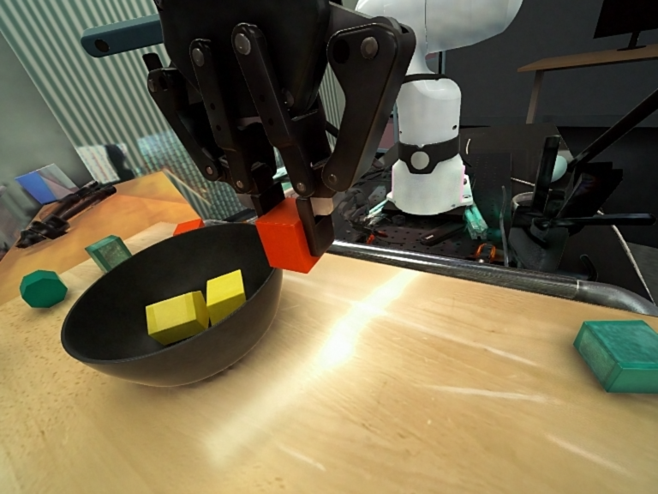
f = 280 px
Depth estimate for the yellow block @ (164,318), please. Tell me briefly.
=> The camera is 0.238 metres from the yellow block @ (164,318).
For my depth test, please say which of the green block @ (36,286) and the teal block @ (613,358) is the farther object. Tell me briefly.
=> The green block is further.
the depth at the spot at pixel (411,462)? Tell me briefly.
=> Somewhere near 0.152 metres.
